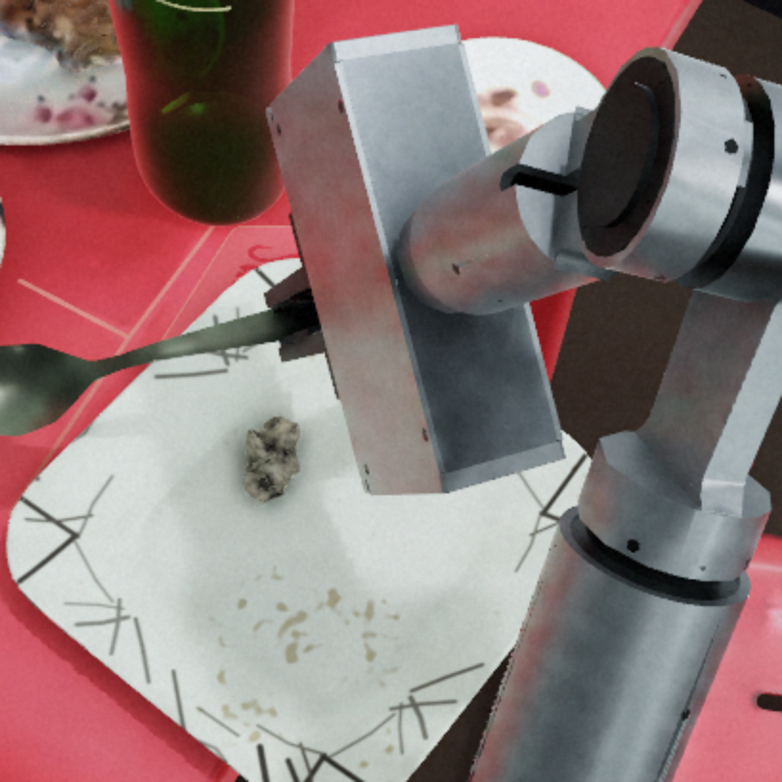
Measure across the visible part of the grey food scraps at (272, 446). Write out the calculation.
Physical size ~ 4.0 cm
Opposite edges: (272, 416), (272, 499)
Apparent size = 499 - 416 = 83 px
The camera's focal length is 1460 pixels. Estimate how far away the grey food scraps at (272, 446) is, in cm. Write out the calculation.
Depth = focal length * physical size / apparent size = 1460 * 4.0 / 83 = 70.4 cm
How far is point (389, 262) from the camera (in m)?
0.446
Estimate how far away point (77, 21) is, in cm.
75.0
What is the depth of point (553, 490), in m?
0.676
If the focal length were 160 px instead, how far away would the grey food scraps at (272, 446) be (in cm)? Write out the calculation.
Depth = focal length * physical size / apparent size = 160 * 4.0 / 83 = 7.7 cm
